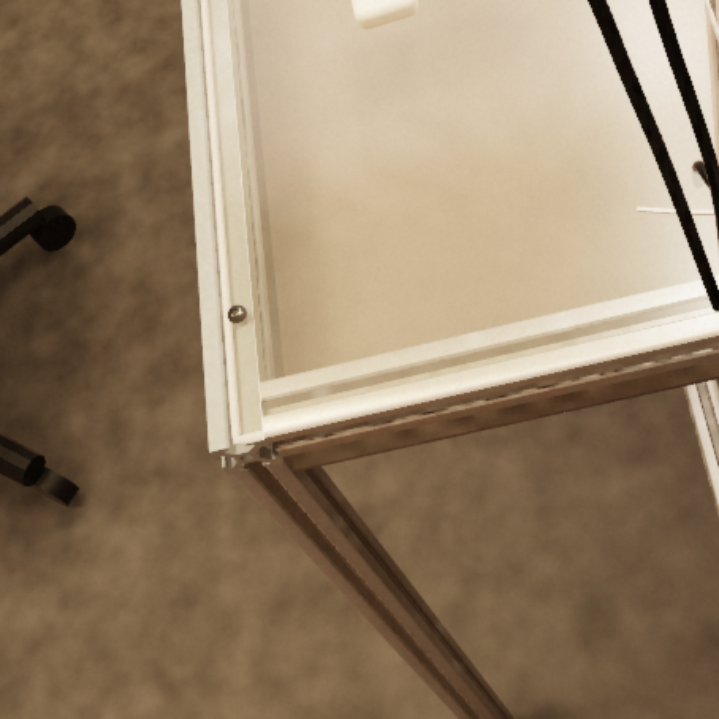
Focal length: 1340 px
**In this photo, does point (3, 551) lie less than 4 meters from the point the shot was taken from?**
yes

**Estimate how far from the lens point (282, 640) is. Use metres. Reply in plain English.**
The distance between the lens and point (282, 640) is 1.42 meters.

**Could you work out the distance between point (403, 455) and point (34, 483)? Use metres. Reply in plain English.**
The distance of point (403, 455) from point (34, 483) is about 0.42 meters.

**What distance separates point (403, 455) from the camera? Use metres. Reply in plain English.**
The distance between the camera and point (403, 455) comes out to 1.48 meters.

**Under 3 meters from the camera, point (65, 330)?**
yes

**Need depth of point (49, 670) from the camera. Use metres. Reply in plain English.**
The estimated depth of point (49, 670) from the camera is 1.48 meters.

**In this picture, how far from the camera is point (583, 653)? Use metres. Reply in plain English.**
From where the picture was taken, point (583, 653) is about 1.33 meters away.

